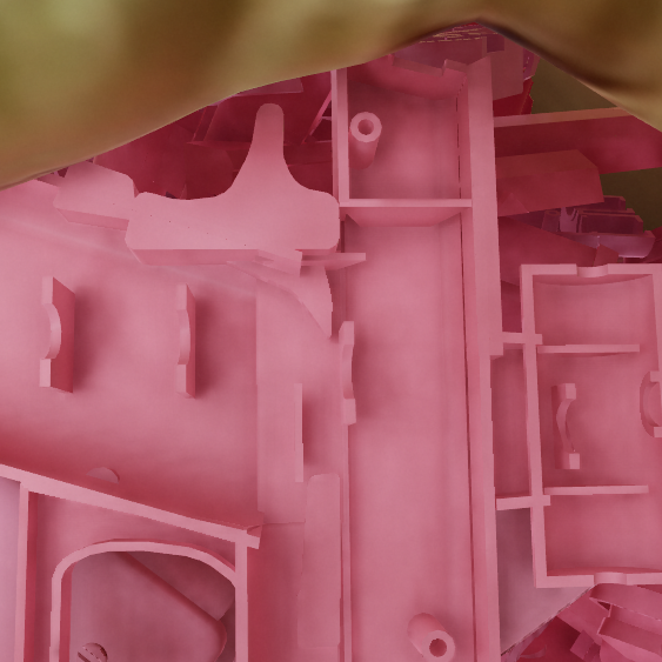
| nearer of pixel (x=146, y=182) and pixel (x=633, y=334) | pixel (x=633, y=334) |
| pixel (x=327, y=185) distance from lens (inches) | 7.4 |
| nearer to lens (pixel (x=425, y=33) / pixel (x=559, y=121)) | pixel (x=425, y=33) |
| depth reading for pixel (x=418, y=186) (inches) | 5.4 |
